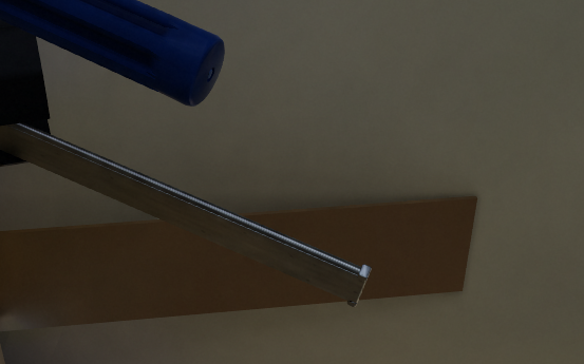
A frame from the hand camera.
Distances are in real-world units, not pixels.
Q: how far away is point (164, 194) from point (306, 280)
A: 0.068m
Q: Depth estimate for point (18, 101), please.
A: 0.337m
Q: how far is it point (66, 163) to point (180, 78)
A: 0.123m
